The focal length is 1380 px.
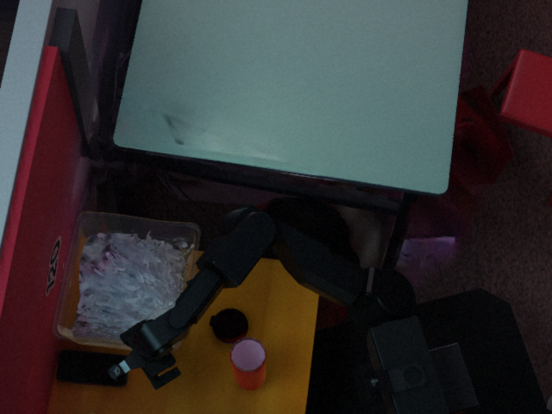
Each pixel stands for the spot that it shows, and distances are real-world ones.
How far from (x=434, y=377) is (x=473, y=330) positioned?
0.609m

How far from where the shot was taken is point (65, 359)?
10.618 ft

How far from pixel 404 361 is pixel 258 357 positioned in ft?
1.184

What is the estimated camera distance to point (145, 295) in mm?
3169

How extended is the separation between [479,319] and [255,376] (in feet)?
2.530

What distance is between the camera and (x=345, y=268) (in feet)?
10.078

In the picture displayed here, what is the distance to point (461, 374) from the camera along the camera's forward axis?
10.324 ft

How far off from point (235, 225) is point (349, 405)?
77.7cm

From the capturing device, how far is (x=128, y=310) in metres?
3.182

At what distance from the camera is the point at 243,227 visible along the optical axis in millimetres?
2952

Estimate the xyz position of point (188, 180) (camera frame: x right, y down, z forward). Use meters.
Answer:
(-0.244, -0.073, 3.857)

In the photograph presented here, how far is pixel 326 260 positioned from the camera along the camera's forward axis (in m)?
3.053

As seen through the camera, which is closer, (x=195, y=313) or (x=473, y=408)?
(x=195, y=313)

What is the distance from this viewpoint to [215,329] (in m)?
3.262

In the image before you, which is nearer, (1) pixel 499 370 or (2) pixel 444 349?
(2) pixel 444 349

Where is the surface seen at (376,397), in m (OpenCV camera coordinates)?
(0.215, 0.407, 2.961)

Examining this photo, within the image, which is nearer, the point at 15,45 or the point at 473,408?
the point at 15,45
